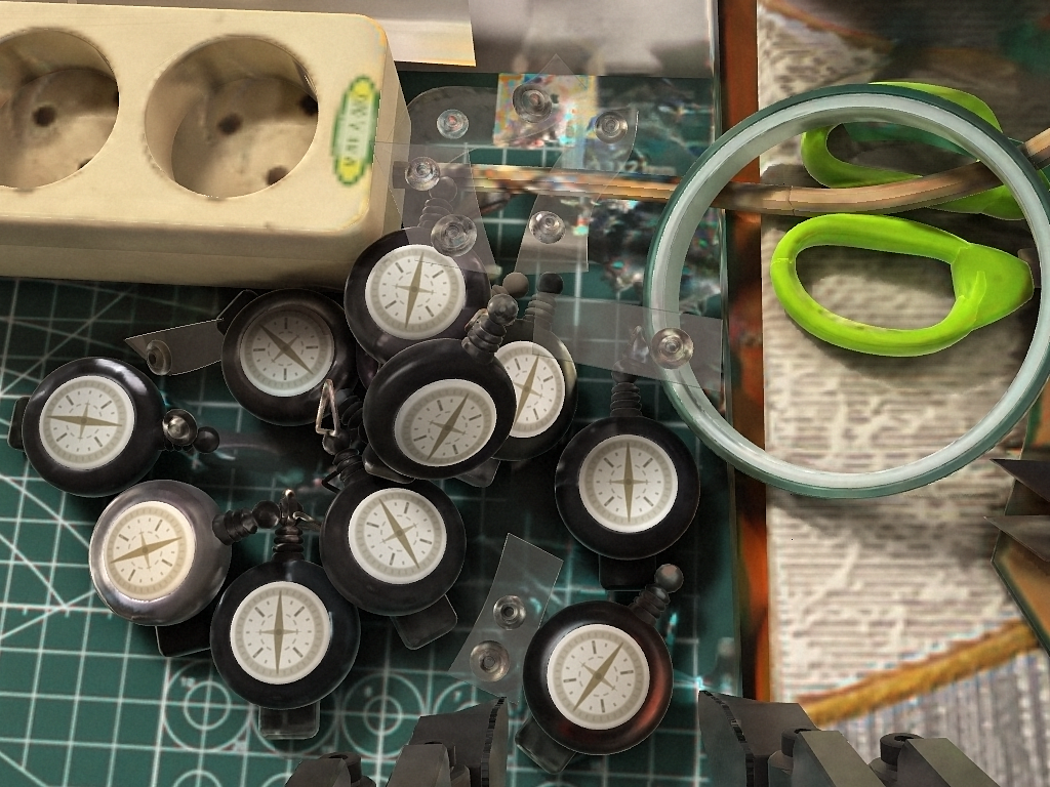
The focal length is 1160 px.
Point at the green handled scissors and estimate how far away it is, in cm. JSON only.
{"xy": [1007, 287], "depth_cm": 24.5}
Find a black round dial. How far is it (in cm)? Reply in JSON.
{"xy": [598, 674], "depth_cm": 24.7}
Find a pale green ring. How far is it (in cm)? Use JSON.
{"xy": [691, 408], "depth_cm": 25.2}
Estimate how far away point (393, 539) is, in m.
0.254
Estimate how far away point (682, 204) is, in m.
0.255
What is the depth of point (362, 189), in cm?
24.9
